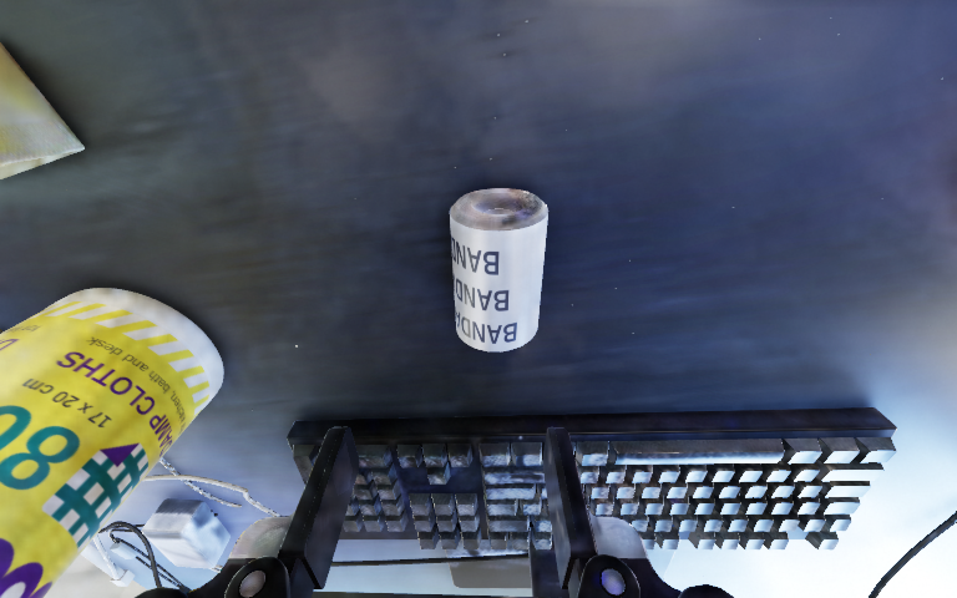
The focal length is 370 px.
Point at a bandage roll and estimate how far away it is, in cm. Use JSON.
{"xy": [500, 283], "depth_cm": 17.1}
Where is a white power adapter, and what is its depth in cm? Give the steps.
Pixel: (206, 540)
Edge pixels: (160, 504), (218, 561)
Size in pixels = √((218 − 160)² + (561 − 504)²) = 81 px
Physical size ≈ 8.5 cm
Distance = focal length × physical size / size in pixels = 370 × 8.5 / 81 = 38.8 cm
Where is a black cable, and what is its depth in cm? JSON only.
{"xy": [948, 521], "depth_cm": 33.4}
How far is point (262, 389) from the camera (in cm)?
27.9
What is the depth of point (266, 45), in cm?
16.1
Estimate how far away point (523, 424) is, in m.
0.276
